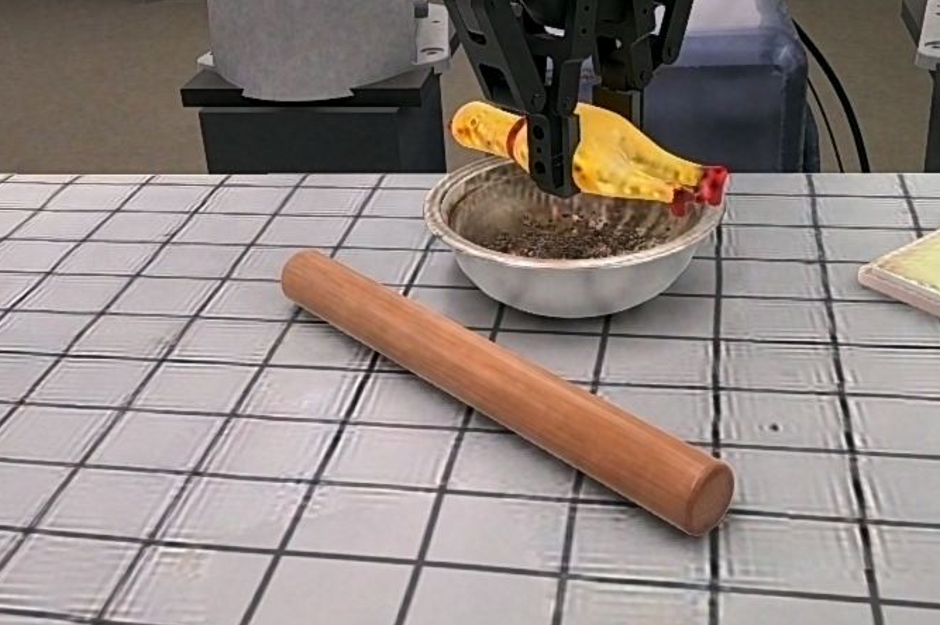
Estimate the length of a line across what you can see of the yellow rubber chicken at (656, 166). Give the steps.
Physical size ≈ 6.2 cm
Endpoints: (578, 145), (722, 185)
Apparent size = √((722 − 578)² + (185 − 145)²) = 149 px
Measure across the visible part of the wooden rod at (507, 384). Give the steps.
Physical size ≈ 2.6 cm
Endpoints: (489, 416), (523, 357)
Apparent size = √((523 − 489)² + (416 − 357)²) = 68 px
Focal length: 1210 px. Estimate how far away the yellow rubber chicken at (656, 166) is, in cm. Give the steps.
Distance = focal length × physical size ÷ apparent size = 1210 × 6.2 ÷ 149 = 50.3 cm
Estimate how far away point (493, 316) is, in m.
0.545
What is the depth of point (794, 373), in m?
0.485
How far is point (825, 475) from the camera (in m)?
0.426
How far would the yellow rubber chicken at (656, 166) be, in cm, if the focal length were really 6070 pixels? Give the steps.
Distance = focal length × physical size ÷ apparent size = 6070 × 6.2 ÷ 149 = 252.6 cm
